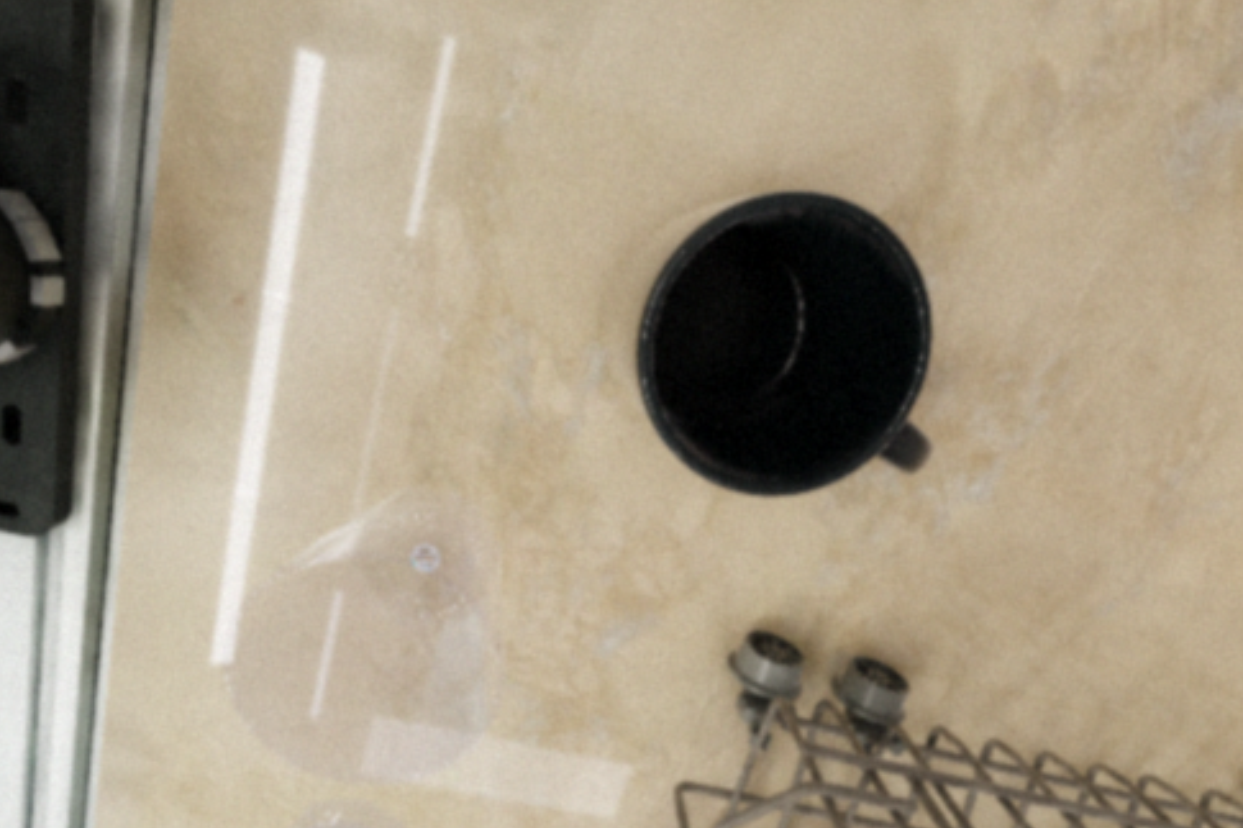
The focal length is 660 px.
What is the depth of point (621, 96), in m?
0.24
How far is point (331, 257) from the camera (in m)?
0.24
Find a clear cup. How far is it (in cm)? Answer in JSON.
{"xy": [378, 631], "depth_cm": 27.0}
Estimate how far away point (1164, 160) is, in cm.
26.0
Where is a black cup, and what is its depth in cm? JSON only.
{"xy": [713, 326], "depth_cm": 25.8}
